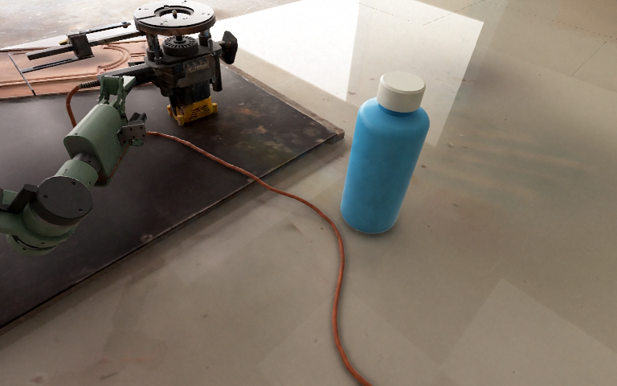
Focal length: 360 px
Question: Estimate the distance from the camera to the cord at (257, 179). (Unit: inches) Format: JSON
Answer: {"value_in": 28.4}

Question: closer one? the blue water flask at (377, 205) / the point at (112, 16)
Format: JSON
Answer: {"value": "blue water flask at (377, 205)"}

Question: Find the distance between the point at (93, 300) and the camera. (Unit: inches) Format: JSON
Answer: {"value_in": 21.7}

